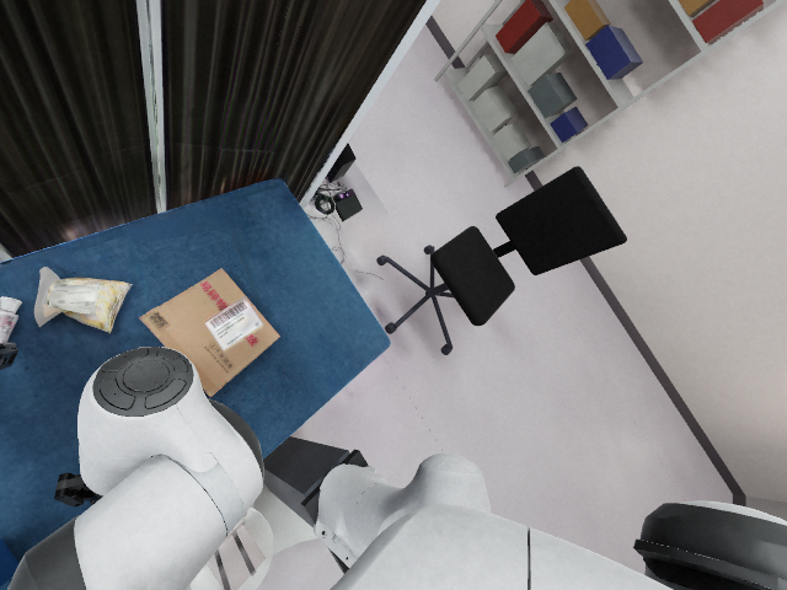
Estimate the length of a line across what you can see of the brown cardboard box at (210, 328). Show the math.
Real span ≈ 19.9 cm
Edge pixels: (180, 293), (244, 367)
Span in the image = √((244 − 180)² + (367 − 293)²) = 98 px
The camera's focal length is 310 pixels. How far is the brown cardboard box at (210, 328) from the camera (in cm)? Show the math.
Depth = focal length × real span ÷ span in the image = 310 × 19.9 ÷ 98 = 62.9 cm
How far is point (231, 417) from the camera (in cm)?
30.9
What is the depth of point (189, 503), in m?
0.238
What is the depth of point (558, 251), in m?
1.552
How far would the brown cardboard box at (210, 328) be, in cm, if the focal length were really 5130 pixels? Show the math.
Depth = focal length × real span ÷ span in the image = 5130 × 19.9 ÷ 98 = 1041.7 cm
